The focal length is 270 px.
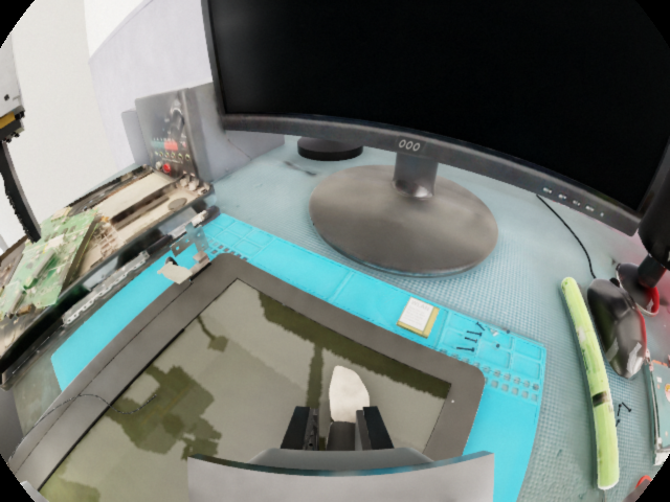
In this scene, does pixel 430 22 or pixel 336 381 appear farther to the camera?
pixel 430 22

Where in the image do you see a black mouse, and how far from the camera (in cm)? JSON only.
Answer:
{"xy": [620, 346], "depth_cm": 13.4}

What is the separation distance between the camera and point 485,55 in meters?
0.147

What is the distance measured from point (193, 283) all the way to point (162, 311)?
0.119ft

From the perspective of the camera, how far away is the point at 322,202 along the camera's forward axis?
0.991ft

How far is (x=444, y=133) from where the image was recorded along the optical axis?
20.9 centimetres

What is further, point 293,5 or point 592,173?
point 293,5

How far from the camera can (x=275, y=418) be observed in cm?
13.3

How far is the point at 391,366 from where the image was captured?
0.523ft

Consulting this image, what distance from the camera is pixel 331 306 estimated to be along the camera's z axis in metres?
0.194

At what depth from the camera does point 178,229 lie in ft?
0.903

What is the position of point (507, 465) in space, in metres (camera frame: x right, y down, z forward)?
(0.107, 0.134, 0.105)

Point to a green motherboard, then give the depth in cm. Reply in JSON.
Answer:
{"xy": [43, 277], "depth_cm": 17.0}

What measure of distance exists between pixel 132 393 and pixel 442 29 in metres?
0.353

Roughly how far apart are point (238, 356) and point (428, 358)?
0.127 metres

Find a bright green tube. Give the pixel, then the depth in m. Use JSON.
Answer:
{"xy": [602, 392], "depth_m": 0.112}

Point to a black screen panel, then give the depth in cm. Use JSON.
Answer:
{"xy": [452, 432], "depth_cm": 12.2}

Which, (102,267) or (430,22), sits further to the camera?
(102,267)

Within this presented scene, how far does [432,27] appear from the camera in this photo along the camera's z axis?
0.151m

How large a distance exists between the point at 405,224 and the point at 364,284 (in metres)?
0.081

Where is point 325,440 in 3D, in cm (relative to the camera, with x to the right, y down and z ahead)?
(-0.6, 10.6, 12.4)
